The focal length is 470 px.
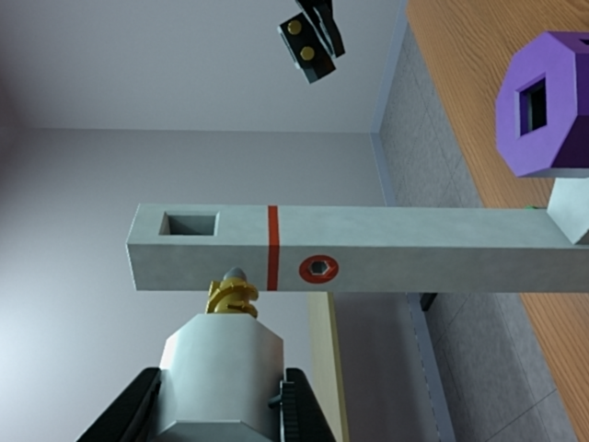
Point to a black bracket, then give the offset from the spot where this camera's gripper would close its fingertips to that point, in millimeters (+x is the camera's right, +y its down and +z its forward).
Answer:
(309, 44), offset (26, -176, 289)

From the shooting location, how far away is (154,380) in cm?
8.2

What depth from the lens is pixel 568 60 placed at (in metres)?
0.134

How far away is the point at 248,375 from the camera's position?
8.0cm

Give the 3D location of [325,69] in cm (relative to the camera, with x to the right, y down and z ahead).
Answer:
(2.6, -12.7, 39.3)

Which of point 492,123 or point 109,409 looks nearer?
point 109,409

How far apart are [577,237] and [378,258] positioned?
0.072m

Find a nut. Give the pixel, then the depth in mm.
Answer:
(571, 138), 135 mm

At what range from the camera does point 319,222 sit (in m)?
0.177

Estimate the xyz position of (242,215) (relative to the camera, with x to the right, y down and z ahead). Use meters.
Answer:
(-0.020, -0.002, 0.178)

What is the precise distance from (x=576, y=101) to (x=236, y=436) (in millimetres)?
123

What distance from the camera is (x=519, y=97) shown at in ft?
0.524

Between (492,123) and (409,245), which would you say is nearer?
(409,245)

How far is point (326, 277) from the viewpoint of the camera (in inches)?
6.96

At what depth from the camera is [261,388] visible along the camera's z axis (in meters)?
0.081

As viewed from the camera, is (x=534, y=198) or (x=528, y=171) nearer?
(x=528, y=171)

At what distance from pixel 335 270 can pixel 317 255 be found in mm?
10

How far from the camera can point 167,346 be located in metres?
0.093
